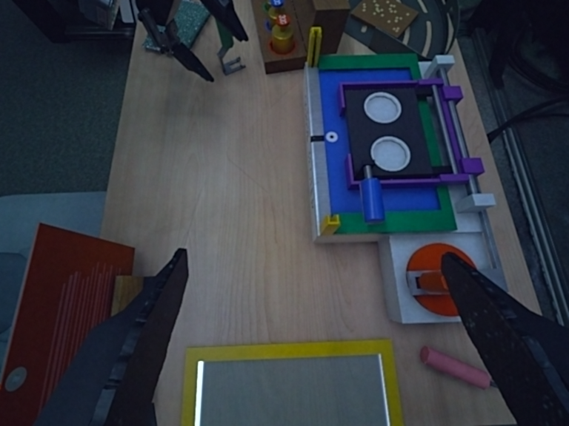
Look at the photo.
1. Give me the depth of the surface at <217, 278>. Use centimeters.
34.0 cm
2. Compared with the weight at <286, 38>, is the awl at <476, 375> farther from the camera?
no
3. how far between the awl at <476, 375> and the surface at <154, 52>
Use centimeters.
68.6 cm
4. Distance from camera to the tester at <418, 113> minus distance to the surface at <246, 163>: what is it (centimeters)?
-6.7 cm
